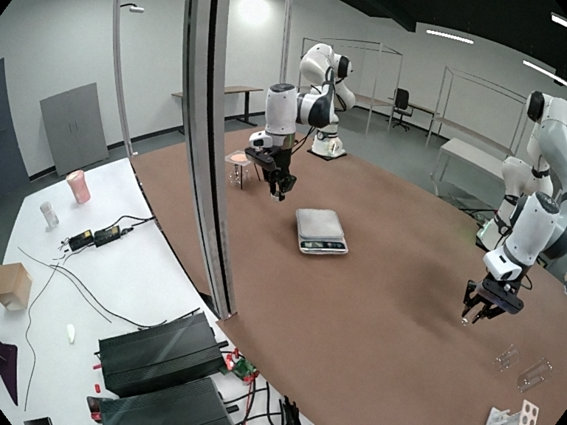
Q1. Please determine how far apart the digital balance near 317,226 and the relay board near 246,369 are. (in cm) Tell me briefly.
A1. Best guess: 48.6 centimetres.

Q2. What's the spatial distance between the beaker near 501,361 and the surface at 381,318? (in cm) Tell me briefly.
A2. Roughly 39.3 centimetres.

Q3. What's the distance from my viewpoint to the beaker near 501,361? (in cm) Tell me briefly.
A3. I'd say 34.3 centimetres.

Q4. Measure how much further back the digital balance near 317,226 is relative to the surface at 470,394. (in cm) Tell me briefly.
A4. 44.0 centimetres more distance.

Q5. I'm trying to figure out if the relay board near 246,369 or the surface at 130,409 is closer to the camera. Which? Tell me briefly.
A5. Closer: the surface at 130,409

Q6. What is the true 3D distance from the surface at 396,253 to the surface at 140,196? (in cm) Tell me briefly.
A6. 103.1 centimetres

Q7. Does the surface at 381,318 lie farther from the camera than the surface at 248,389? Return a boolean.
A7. true

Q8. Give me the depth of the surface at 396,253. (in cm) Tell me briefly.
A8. Its depth is about 73.5 centimetres.

